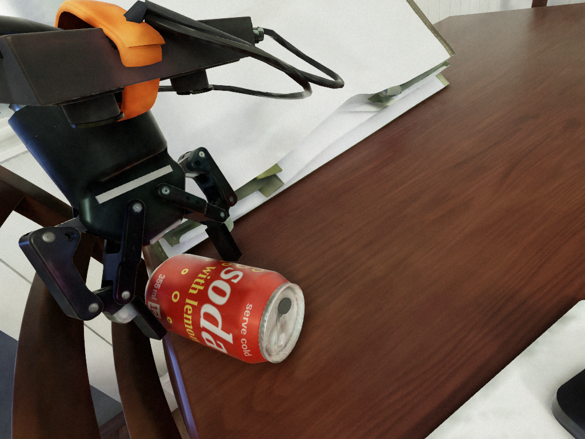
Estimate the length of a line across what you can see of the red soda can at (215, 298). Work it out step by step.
True size ≈ 12.7 cm
Opposite edges: (152, 272), (299, 333)
Apparent size = √((299 − 152)² + (333 − 272)²) = 159 px
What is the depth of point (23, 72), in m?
0.098
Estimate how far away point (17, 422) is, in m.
0.188
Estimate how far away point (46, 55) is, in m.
0.102
